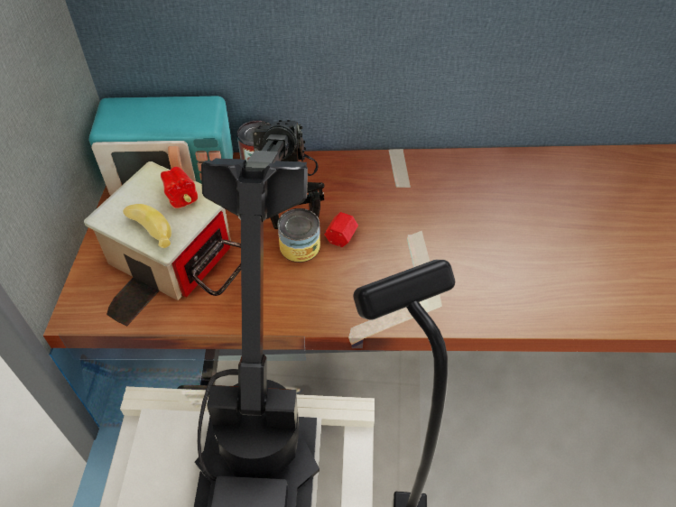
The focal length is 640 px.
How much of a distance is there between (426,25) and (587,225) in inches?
16.73

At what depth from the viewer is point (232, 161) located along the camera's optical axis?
656 millimetres

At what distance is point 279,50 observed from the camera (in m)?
1.017

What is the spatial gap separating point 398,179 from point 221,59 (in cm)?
36.3

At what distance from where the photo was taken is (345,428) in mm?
862

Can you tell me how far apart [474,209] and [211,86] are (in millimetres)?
489

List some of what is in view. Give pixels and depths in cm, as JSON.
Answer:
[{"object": "yellow banana", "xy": [163, 229], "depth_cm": 88.9}, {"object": "red bell pepper", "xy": [179, 180], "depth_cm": 93.2}, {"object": "red hexagonal block", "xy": [347, 224], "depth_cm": 102.7}]

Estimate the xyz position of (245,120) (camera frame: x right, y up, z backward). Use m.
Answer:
(-0.162, 0.234, -1.124)

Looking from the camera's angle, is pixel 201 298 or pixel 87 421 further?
pixel 87 421

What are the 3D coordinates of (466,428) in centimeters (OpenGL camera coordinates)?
(32.7, -44.8, -163.6)

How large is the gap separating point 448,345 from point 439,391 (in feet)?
1.378

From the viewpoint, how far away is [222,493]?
0.727 meters

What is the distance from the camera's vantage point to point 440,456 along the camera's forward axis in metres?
1.591

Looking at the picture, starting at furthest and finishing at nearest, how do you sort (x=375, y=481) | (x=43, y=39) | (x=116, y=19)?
(x=375, y=481), (x=116, y=19), (x=43, y=39)

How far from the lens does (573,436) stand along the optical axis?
1628 mm

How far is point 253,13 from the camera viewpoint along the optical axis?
0.965 meters

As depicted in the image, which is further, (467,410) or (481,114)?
(467,410)

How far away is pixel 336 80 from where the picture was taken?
1.067 meters
